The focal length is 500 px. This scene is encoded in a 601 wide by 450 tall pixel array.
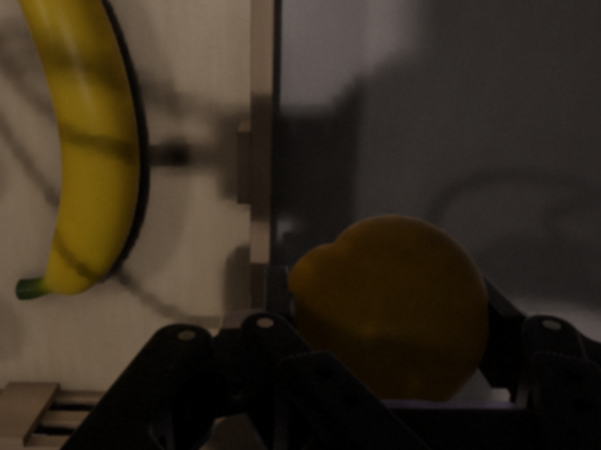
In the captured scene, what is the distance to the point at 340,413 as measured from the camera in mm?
83

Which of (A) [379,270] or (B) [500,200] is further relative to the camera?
(B) [500,200]

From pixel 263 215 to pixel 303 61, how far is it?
0.08 metres

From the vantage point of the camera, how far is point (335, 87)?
251 millimetres

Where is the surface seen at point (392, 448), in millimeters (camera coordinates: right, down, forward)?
(14, 34, 76)

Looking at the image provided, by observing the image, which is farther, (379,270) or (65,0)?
(65,0)

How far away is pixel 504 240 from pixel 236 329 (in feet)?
0.65

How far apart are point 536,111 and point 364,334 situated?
0.612ft

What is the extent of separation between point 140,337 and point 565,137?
0.817ft

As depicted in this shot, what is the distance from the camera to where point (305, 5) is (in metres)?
0.24

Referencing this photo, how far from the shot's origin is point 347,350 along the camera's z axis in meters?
0.13

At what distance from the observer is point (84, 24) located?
0.20 metres

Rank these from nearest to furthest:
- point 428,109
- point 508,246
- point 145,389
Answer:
point 145,389 → point 428,109 → point 508,246

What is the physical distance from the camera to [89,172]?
213 mm

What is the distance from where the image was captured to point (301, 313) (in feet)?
0.46

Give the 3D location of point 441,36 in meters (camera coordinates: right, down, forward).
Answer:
(0.066, -0.089, 0.248)

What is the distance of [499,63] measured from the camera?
0.25 metres
